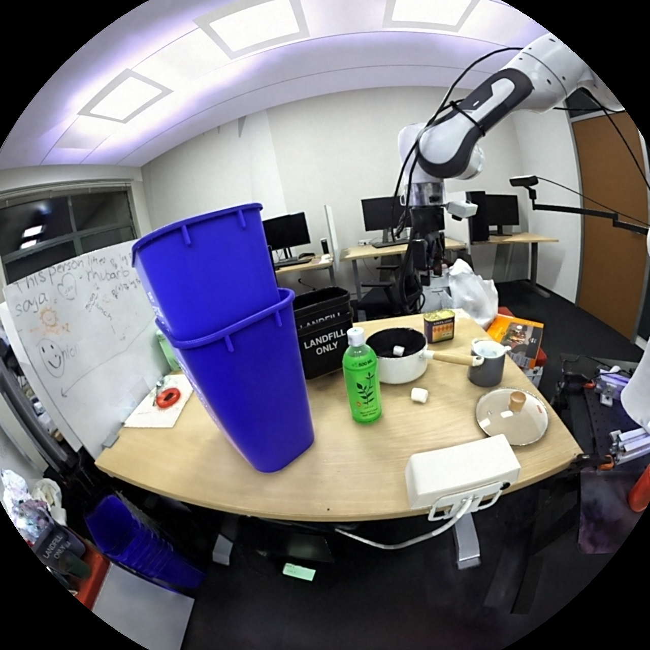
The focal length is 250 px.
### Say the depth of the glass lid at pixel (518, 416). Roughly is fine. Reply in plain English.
The glass lid at pixel (518, 416) appears at a camera distance of 37 centimetres.

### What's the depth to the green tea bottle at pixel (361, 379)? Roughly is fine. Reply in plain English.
From where the picture was taken, the green tea bottle at pixel (361, 379) is about 45 centimetres away.

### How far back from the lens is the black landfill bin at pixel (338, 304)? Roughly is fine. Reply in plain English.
The camera is separated from the black landfill bin at pixel (338, 304) by 62 centimetres.

